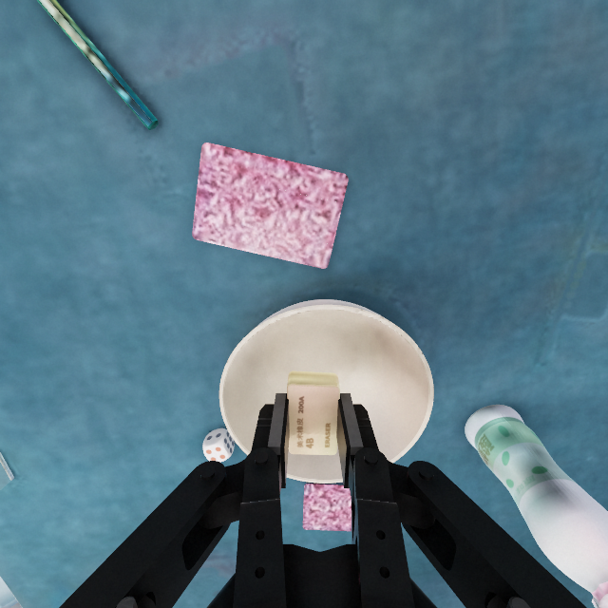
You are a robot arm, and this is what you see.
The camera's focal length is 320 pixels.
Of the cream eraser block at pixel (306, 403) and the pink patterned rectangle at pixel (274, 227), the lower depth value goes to the cream eraser block.
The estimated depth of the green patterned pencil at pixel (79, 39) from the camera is 16 cm.
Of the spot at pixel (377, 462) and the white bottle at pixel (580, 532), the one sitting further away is the white bottle at pixel (580, 532).
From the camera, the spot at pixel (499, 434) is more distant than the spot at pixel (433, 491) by 11 cm.
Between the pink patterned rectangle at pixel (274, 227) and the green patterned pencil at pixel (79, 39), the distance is 13 cm.
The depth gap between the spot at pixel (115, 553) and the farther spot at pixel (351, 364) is 13 cm.
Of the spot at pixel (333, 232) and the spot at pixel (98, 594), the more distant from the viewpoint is the spot at pixel (333, 232).
